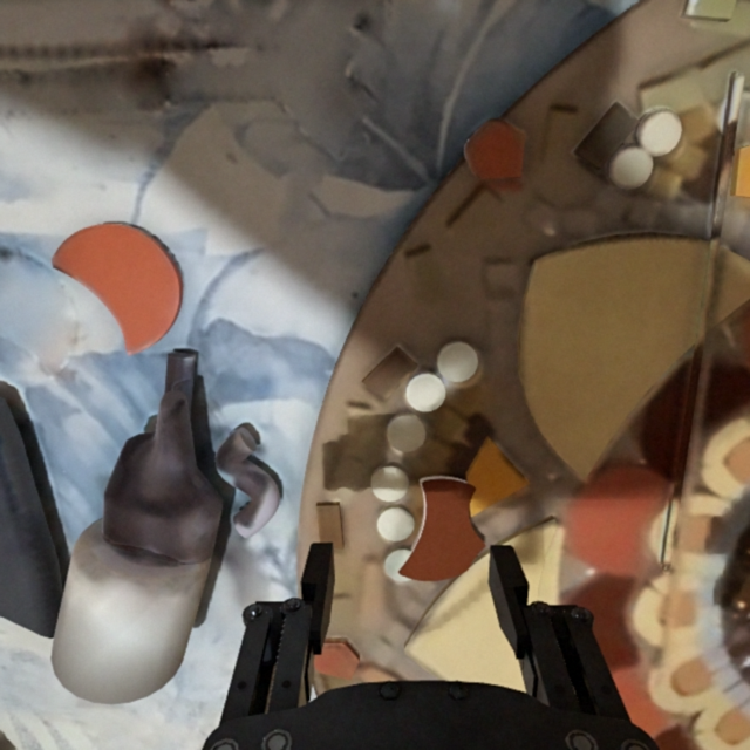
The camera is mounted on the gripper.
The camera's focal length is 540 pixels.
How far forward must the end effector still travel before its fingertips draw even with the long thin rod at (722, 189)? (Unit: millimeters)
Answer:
54
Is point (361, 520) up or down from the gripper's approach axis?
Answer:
down
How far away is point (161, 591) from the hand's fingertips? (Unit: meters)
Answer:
0.094
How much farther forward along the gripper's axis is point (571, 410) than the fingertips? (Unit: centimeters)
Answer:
5.0
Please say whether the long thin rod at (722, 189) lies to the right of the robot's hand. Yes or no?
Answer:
yes
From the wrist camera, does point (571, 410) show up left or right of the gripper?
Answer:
right
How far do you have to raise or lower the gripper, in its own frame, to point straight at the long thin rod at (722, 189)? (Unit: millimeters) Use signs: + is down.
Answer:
-116
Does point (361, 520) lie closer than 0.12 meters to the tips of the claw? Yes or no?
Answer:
yes
